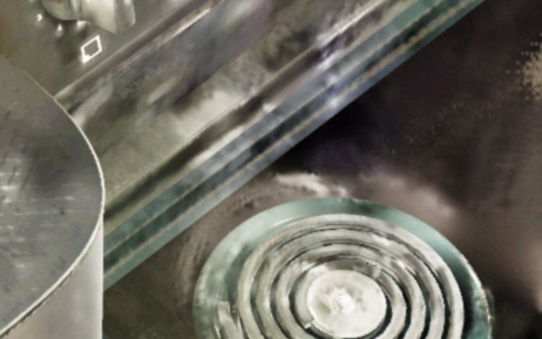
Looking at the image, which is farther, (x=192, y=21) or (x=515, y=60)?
(x=515, y=60)

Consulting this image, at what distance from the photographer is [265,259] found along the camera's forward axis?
6.059 ft

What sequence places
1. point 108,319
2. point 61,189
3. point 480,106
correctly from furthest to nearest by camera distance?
point 480,106, point 108,319, point 61,189

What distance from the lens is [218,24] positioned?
6.052 feet

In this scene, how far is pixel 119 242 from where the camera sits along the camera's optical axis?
5.950 feet

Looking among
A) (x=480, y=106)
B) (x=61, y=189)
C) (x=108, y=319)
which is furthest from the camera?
(x=480, y=106)

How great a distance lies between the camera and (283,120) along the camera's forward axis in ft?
6.187

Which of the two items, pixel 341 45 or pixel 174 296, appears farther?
pixel 341 45

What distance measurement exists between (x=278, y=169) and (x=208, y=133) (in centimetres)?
5.1

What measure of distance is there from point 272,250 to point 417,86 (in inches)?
6.85

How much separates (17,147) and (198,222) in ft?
0.998

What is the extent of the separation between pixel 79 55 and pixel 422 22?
338mm

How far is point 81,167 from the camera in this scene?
5.097 ft

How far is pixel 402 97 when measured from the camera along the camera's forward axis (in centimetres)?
192.1

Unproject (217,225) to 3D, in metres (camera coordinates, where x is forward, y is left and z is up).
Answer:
(1.843, 0.033, -0.034)

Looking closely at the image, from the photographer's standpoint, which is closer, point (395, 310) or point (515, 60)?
point (395, 310)

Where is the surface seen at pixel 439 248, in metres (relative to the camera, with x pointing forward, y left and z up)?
(1.842, -0.103, -0.048)

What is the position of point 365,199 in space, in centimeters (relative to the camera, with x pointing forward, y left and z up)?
(186.6, -5.8, -1.9)

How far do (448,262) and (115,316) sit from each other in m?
0.207

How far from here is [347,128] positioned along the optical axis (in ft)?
6.237

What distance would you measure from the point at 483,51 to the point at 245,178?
0.193 meters

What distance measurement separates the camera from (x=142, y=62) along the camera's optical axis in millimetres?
1798

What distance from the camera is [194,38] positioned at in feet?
6.007
